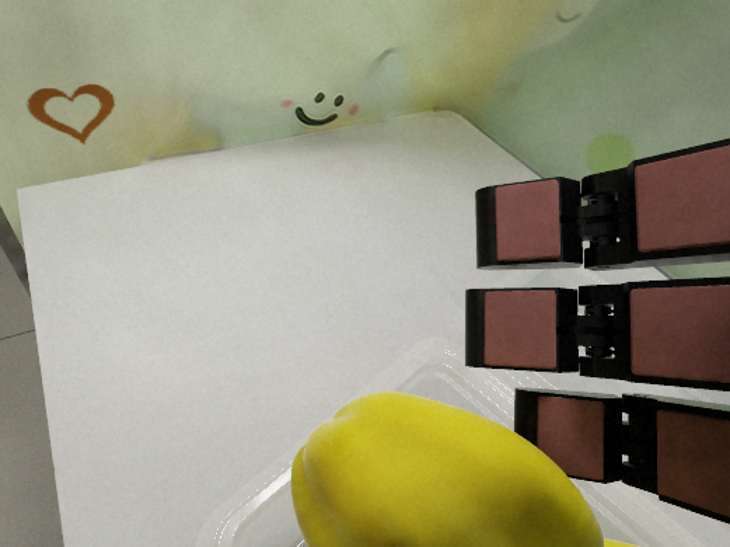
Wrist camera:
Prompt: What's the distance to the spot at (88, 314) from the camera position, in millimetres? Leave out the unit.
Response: 303

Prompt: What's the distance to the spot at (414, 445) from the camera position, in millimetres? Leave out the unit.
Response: 126

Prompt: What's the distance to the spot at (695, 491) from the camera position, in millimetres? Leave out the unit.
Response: 125

